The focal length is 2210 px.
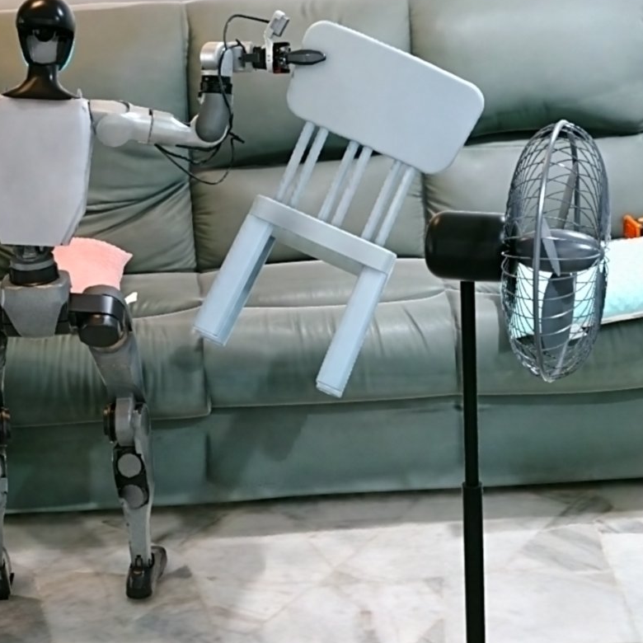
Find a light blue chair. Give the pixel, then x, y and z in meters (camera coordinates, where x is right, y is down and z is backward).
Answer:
[413,91], at (0.178, -0.445, -4.288)

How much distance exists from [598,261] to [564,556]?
1396mm

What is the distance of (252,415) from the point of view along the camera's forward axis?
15.810ft

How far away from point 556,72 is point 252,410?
42.80 inches

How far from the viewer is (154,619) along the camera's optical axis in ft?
14.829

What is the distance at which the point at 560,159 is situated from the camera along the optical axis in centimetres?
522.3

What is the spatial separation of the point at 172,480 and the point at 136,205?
0.704m

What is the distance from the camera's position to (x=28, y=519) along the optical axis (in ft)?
16.224

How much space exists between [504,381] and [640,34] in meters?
0.990

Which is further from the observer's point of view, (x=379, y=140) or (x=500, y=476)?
(x=500, y=476)

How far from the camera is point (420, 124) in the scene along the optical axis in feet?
14.091

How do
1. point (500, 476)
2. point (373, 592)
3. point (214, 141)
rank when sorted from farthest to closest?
point (500, 476), point (373, 592), point (214, 141)

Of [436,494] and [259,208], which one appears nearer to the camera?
[259,208]

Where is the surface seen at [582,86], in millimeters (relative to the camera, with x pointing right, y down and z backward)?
(606, -547, -5147)

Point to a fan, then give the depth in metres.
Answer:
(478, 241), 3.450 metres

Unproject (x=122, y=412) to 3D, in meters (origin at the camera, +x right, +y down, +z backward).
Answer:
(-0.407, 0.186, -4.515)

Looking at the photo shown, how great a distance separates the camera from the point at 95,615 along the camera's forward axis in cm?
454.6

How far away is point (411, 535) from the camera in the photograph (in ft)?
15.745

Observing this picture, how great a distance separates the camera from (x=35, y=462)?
4839 millimetres
